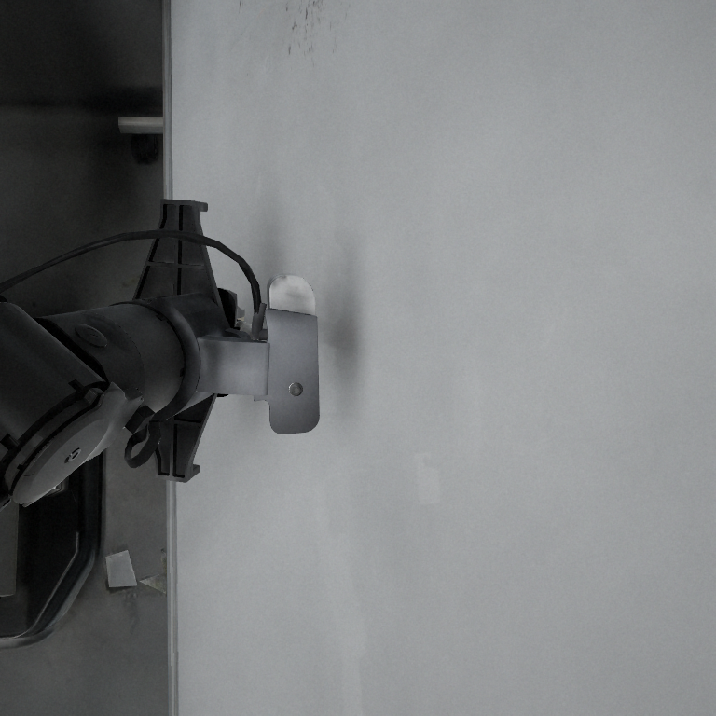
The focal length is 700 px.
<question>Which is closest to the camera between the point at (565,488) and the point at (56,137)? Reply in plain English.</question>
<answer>The point at (565,488), by the look of it.</answer>
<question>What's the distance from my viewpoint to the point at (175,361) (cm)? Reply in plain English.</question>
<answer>33.1 centimeters.</answer>
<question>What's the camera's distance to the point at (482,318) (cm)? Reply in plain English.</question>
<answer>39.2 centimeters or so.</answer>
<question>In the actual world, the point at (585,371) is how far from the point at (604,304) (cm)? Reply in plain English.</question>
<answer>Estimated: 3.3 centimeters.</answer>
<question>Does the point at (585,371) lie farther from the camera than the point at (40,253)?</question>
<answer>no</answer>
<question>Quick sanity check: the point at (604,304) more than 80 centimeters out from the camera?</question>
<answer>no</answer>
